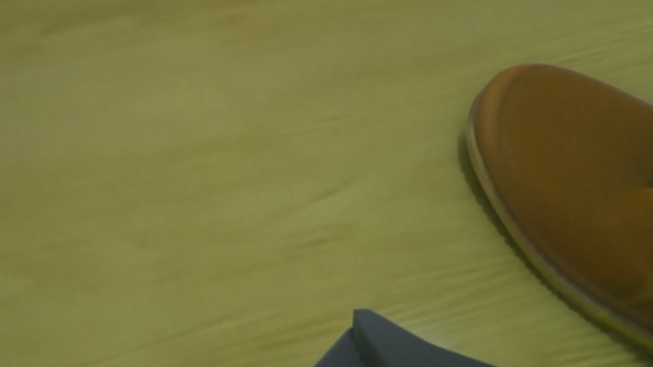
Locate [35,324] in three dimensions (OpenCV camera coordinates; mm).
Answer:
(-135, 66, 367)

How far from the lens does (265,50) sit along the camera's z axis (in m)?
0.457

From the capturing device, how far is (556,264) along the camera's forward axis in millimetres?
368

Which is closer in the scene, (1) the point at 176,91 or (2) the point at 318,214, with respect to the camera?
(2) the point at 318,214

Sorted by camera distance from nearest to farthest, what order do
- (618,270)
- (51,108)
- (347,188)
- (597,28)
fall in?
(618,270)
(347,188)
(51,108)
(597,28)

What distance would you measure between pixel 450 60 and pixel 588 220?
5.64 inches

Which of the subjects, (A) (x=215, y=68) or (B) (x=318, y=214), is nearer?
(B) (x=318, y=214)

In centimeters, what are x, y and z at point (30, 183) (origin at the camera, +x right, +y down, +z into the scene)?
(-15.3, 0.0, 40.8)

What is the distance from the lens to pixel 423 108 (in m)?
0.435

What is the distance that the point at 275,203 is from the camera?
402 mm

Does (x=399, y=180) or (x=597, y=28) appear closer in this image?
(x=399, y=180)

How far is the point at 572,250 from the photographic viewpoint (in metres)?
0.355

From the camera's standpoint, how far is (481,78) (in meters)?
0.446

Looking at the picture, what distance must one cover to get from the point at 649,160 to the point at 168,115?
24.4cm

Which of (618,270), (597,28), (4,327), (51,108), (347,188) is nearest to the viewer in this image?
(618,270)

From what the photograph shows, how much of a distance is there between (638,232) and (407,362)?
11.12 inches

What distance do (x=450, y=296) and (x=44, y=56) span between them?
26.6 centimetres

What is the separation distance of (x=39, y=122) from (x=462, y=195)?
23.0cm

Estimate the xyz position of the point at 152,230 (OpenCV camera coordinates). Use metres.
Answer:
(-0.086, 0.023, 0.394)

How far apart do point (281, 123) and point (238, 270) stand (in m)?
0.090

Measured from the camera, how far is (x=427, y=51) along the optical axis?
0.457 meters

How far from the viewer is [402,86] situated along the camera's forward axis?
44.3 centimetres

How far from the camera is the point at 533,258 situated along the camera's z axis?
0.377 meters
